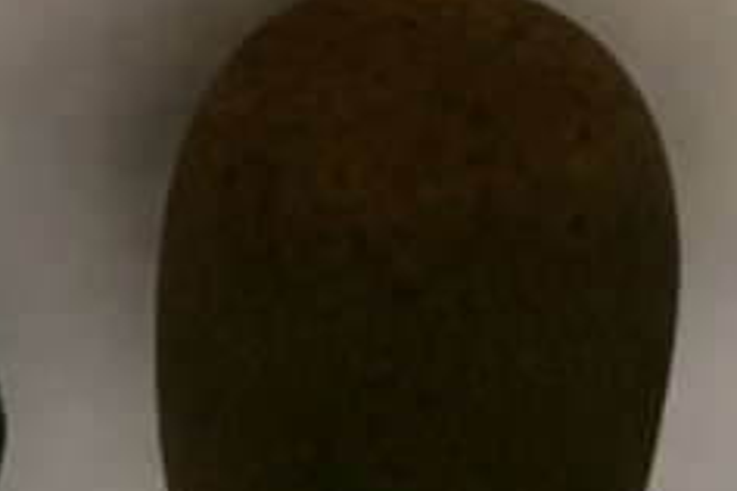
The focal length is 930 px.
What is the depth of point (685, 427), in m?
0.147
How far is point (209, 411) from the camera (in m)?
0.081
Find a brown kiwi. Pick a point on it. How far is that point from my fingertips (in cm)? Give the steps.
Where the fingertips would meet: at (451, 356), depth ≈ 9.5 cm
Brown kiwi: at (486, 399), depth ≈ 7.2 cm
Forward = object depth − fingertip depth = 7.2 − 9.5 = -2.3 cm
Right of the fingertips ≈ 0.1 cm
Down from the fingertips ≈ -0.1 cm
Straight-line distance = √(forward² + right² + down²) = √((-2.3)² + 0.1² + (-0.1)²) = 2.3 cm
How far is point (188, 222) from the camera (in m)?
0.082
